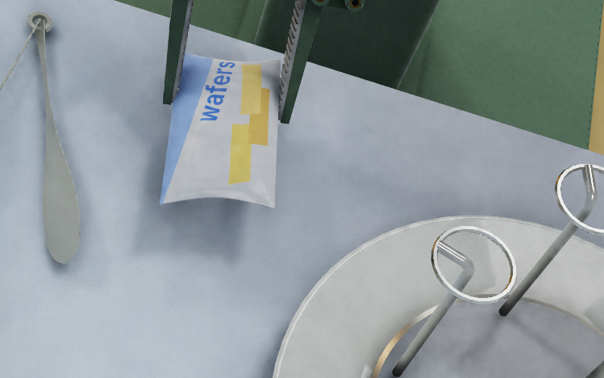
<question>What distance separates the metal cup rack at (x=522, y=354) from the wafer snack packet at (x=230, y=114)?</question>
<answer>21.0 cm.</answer>
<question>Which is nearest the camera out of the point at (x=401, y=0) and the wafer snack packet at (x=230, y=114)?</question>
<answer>The wafer snack packet at (x=230, y=114).</answer>
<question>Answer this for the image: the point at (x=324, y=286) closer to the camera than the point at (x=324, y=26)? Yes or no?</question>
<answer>Yes.</answer>
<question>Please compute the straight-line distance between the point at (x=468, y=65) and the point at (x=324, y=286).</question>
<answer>59.9 cm.</answer>
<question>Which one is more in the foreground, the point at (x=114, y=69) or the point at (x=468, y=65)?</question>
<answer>The point at (x=114, y=69).</answer>
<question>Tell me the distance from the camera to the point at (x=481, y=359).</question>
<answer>63.4 cm.</answer>
